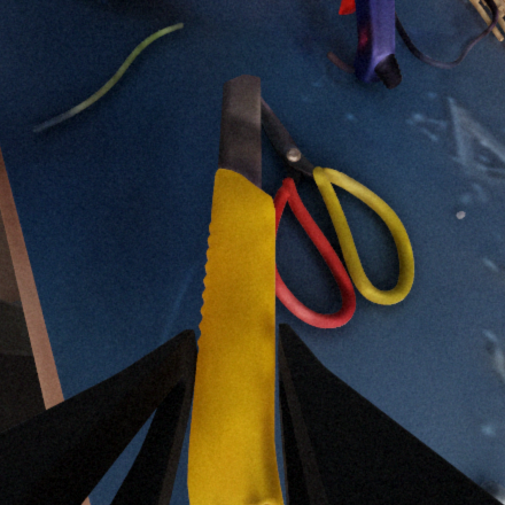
Prompt: The scissors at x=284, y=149 on the left side of the tool?
[A] Yes
[B] No
Response: [B] No

Prompt: Is the hot glue gun at x=377, y=13 right of the gripper or left of it?
[A] left
[B] right
Response: [B] right

Prompt: Is the gripper going to be short of the scissors even after moving 6 cm in the direction it points?
[A] No
[B] Yes
Response: [B] Yes

Prompt: After a 40 cm push forward along its pointing axis, is the end effector still shy of the hot glue gun at x=377, y=13?
[A] No
[B] Yes
Response: [A] No

